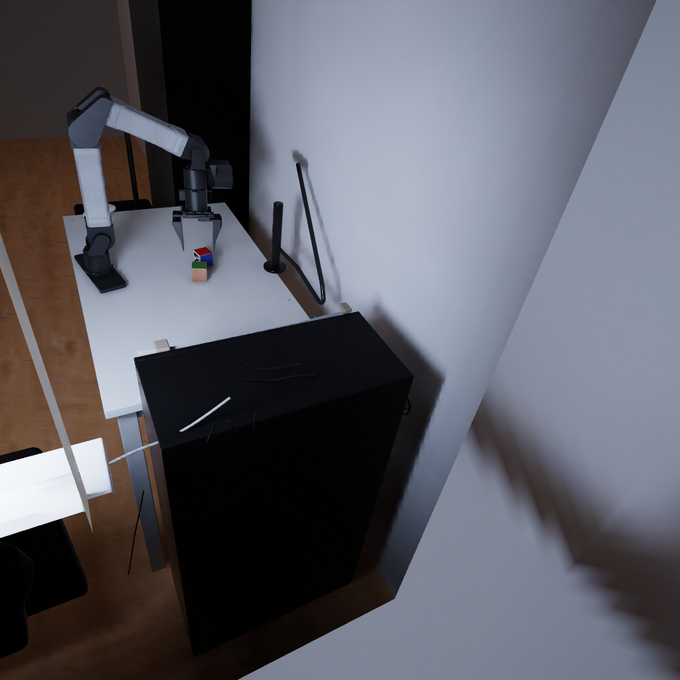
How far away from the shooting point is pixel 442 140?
898mm

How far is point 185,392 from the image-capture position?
0.85 meters

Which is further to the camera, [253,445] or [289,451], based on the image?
[289,451]

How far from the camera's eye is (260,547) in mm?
1097

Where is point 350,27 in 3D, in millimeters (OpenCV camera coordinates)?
(24, -681, 1078)

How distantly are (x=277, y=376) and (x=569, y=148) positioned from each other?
1.939 feet

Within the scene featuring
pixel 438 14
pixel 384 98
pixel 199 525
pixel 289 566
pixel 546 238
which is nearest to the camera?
pixel 546 238

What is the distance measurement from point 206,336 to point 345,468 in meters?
0.46

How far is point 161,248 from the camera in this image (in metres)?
1.48

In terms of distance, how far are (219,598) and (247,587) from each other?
0.07m

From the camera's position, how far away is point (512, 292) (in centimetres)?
82.5

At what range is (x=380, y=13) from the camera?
0.98 m

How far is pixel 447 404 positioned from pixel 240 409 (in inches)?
17.63

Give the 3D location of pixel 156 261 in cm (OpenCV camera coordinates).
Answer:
(-52.7, -22.4, 142.1)

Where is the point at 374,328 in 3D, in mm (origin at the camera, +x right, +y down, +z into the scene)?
(88, -29, 1254)

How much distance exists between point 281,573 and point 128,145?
1395 mm

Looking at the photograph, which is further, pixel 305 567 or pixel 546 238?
pixel 305 567

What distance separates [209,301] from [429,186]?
655mm

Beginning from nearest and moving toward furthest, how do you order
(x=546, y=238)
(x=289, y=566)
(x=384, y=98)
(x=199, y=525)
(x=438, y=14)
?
(x=546, y=238), (x=438, y=14), (x=199, y=525), (x=384, y=98), (x=289, y=566)

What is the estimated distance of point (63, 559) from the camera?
0.99m

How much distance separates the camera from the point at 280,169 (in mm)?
1579

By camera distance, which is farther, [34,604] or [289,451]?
[34,604]

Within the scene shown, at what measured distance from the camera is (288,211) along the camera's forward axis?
5.219 feet
